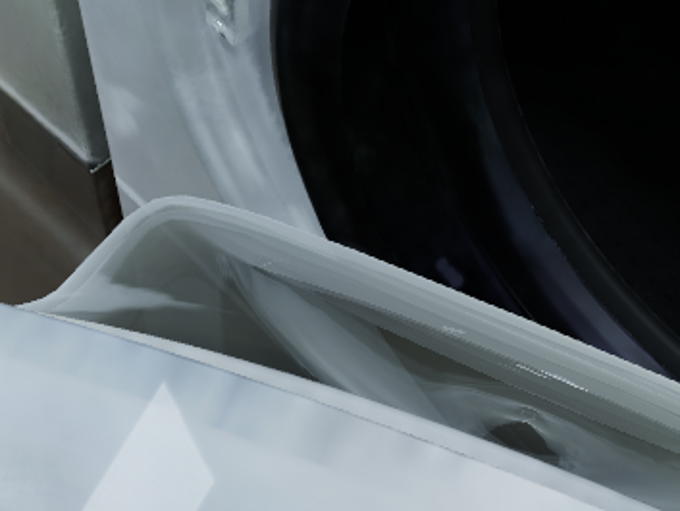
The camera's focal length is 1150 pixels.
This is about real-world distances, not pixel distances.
- line length point (540, 56) to point (517, 465): 59.8 cm
- distance camera to point (540, 56): 74.3 cm
- depth reading for point (494, 278): 66.0 cm
- depth order point (517, 465) vs point (428, 205) - farther: point (428, 205)
- depth to point (496, 270): 66.4 cm
